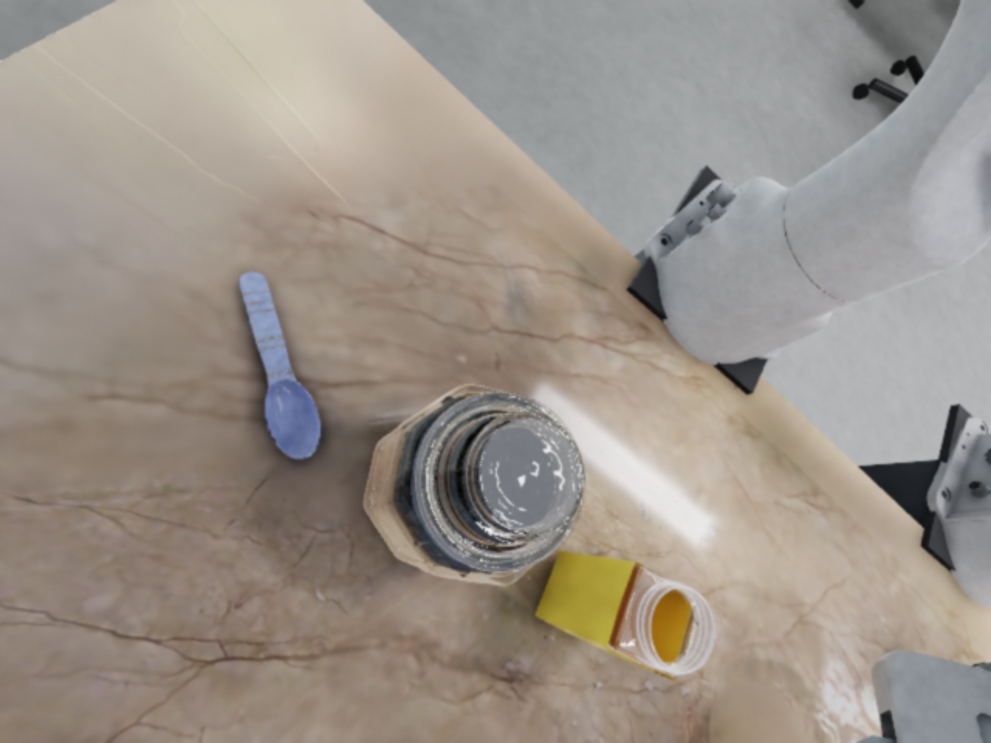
Set the gripper width for the yellow jar seen at (654,604): how wide is it?
about 6.0 cm
The glass jar seen at (397,457) vs the blue scoop seen at (296,431), which is nearer the lens?
the glass jar
Find the distance between the yellow jar seen at (654,604) and the camera.
about 31.0 cm
